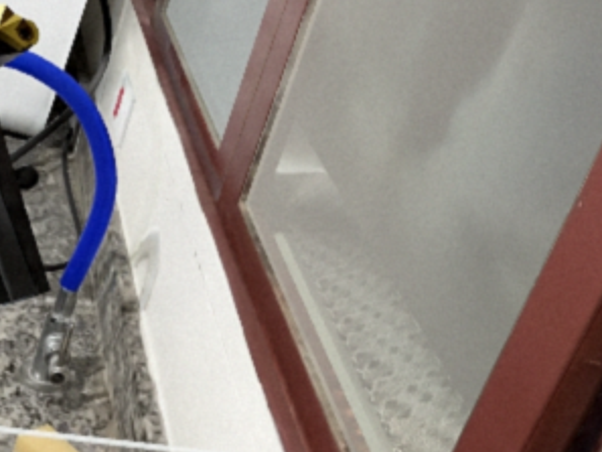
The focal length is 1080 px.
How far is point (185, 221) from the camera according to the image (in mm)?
1044

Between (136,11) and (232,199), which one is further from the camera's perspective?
(136,11)

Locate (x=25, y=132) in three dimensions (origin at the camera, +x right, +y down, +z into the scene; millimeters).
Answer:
(-395, -133, 1559)

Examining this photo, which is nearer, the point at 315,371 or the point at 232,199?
the point at 315,371

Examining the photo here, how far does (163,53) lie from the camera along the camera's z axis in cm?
137.4

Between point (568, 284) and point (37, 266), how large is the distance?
0.865ft

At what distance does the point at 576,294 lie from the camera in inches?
19.18

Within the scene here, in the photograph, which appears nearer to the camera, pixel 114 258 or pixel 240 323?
pixel 240 323

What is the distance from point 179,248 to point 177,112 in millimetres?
209

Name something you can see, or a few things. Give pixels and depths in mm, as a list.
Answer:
- tap (59,351): 1020 mm

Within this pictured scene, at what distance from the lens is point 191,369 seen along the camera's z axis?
93.3cm

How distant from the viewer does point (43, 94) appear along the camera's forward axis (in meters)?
1.534

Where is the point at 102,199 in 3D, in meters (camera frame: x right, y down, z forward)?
(-0.184, -0.024, 1.007)

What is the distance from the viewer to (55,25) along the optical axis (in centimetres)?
149.2

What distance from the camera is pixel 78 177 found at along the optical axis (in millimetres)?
1540

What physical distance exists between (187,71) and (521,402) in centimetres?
81.5

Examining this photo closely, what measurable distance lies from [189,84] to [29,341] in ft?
1.096

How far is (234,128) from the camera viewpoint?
1.027 meters
